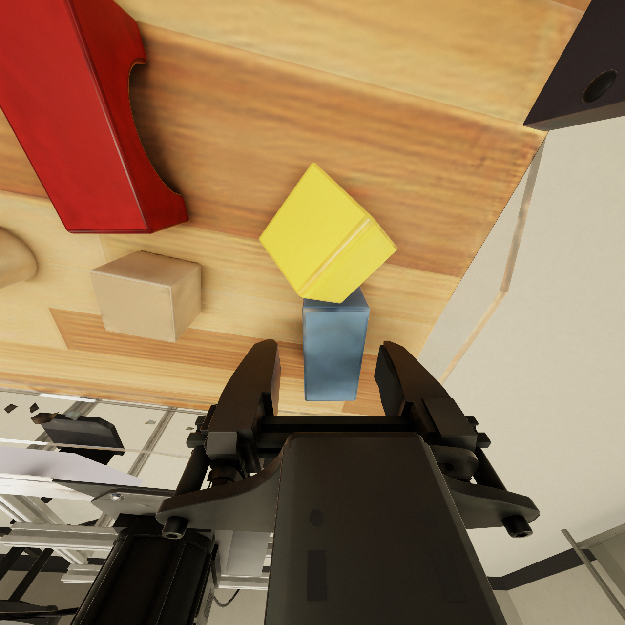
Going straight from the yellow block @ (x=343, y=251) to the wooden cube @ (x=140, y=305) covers 8.7 centimetres.
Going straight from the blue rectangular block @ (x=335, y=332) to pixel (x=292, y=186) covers 6.6 centimetres.
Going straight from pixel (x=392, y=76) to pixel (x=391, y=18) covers 1.4 centimetres.
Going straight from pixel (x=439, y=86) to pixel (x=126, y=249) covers 14.9 centimetres.
